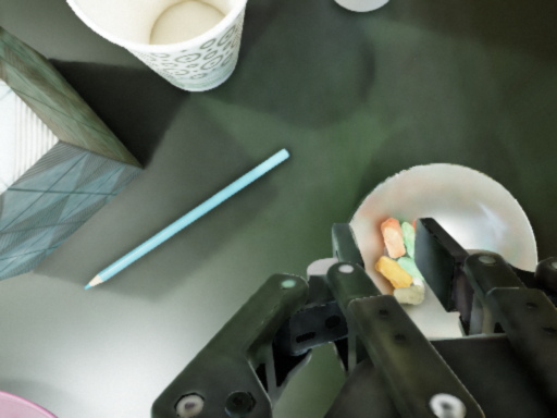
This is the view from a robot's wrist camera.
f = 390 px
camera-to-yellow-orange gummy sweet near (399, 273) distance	11.1 inches.
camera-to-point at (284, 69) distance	11.3 inches.
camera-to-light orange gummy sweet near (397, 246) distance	11.2 inches.
